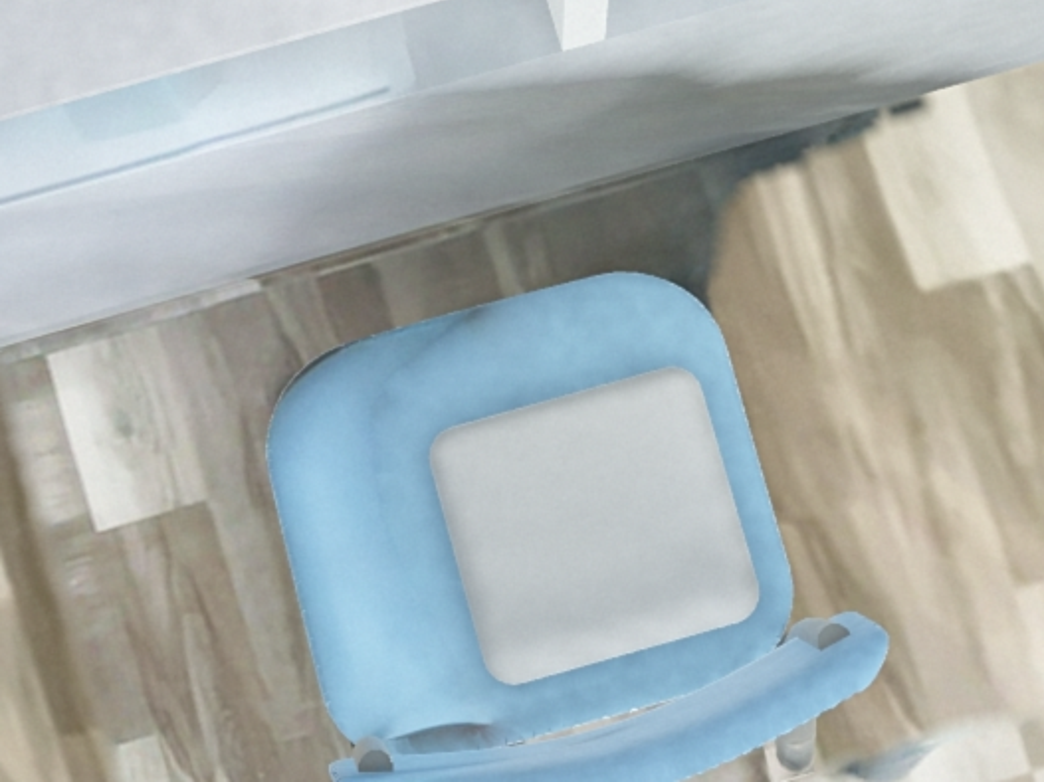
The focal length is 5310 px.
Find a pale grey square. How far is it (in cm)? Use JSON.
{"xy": [571, 491], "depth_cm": 429.7}
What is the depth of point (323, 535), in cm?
433.0
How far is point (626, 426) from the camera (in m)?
4.311
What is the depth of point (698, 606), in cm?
426.9
